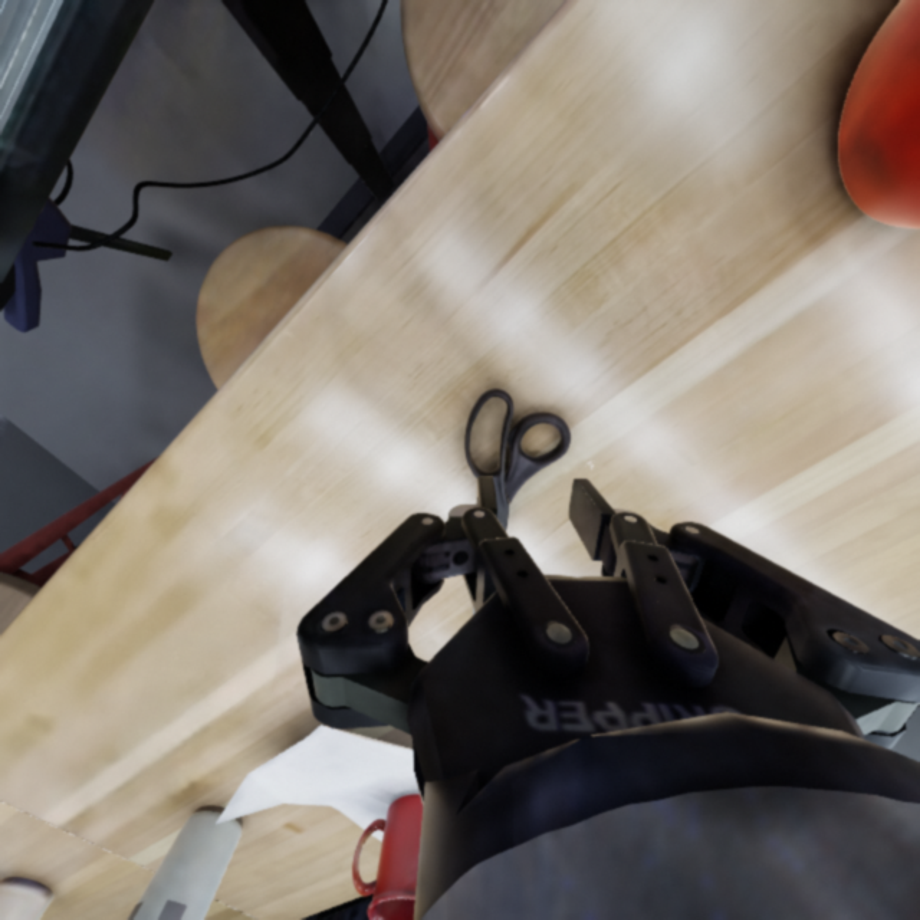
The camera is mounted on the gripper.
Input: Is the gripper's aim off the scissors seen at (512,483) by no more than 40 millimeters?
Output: yes
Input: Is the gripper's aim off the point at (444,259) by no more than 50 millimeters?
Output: no
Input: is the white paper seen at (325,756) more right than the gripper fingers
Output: no
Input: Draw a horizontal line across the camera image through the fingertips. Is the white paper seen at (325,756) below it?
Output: yes
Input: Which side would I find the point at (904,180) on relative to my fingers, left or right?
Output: right
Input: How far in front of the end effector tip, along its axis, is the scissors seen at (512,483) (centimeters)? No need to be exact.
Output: approx. 6 centimeters
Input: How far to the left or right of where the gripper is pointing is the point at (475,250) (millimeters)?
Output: 29 millimeters left
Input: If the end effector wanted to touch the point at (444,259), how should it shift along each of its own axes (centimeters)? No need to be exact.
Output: 5 centimeters left, 12 centimeters up and 7 centimeters forward
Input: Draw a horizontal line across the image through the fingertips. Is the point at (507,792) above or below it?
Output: below
